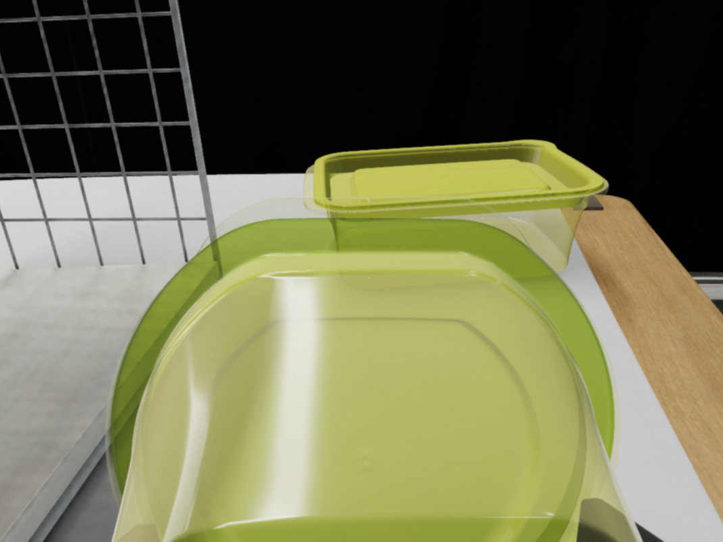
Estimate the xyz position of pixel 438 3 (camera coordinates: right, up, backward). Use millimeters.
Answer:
(140, 486, -1090)

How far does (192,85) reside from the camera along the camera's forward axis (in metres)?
1.239

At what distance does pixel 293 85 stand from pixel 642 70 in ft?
2.194

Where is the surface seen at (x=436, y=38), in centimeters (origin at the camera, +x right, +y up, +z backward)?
(13.9, 43.2, -111.5)

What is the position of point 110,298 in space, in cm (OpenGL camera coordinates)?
(-12.2, -1.3, -29.2)

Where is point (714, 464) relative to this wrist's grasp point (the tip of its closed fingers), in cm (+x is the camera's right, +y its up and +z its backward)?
(12.9, -2.6, -11.9)

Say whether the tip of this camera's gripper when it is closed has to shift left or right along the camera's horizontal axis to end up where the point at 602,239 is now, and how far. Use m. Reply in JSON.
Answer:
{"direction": "right", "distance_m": 0.166}

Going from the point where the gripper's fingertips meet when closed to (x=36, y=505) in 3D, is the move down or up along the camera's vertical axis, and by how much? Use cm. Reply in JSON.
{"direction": "down", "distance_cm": 2.1}

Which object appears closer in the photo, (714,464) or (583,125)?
(714,464)

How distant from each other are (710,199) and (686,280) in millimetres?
985

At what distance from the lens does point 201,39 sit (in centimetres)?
119.6

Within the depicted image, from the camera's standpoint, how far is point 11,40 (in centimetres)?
121.2

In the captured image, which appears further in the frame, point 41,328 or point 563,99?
point 563,99

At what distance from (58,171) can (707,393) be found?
1.380m

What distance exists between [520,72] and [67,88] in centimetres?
93.1

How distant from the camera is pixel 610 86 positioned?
1.116 meters

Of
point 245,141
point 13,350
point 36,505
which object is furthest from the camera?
point 245,141

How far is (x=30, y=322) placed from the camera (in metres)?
0.275

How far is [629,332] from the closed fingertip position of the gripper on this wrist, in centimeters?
24.6

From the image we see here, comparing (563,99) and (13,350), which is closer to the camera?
(13,350)

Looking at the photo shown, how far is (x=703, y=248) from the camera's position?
1.235m

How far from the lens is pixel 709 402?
0.255 metres

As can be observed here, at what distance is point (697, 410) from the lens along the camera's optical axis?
0.821 ft

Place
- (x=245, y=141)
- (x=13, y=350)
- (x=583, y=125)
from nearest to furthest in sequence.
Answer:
(x=13, y=350), (x=583, y=125), (x=245, y=141)

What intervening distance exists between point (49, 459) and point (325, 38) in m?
1.108

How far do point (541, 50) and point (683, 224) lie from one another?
45.7 centimetres

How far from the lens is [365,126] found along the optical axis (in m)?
1.216
